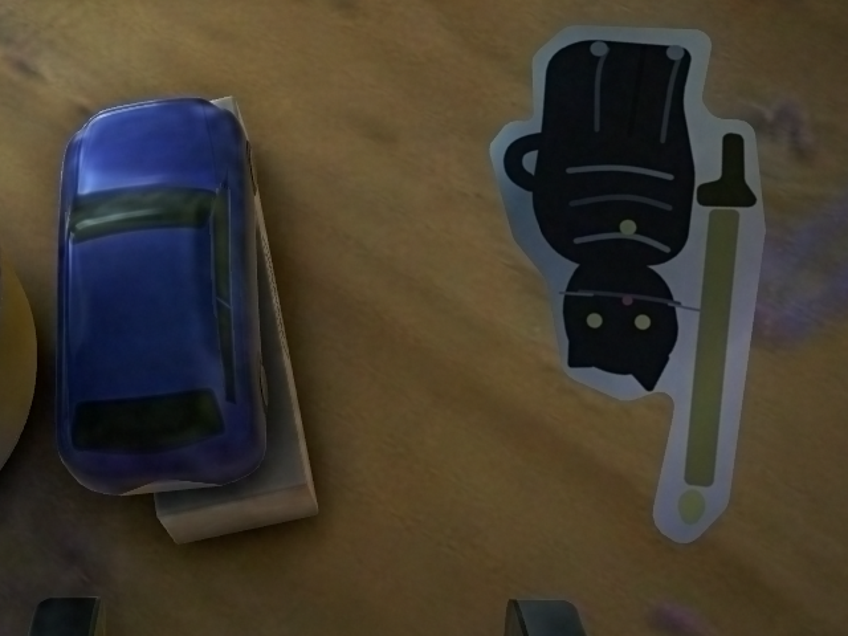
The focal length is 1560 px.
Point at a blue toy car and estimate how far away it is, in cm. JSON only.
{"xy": [133, 289], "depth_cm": 23.7}
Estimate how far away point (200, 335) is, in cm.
23.3
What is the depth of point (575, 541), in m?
0.248
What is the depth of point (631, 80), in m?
0.280
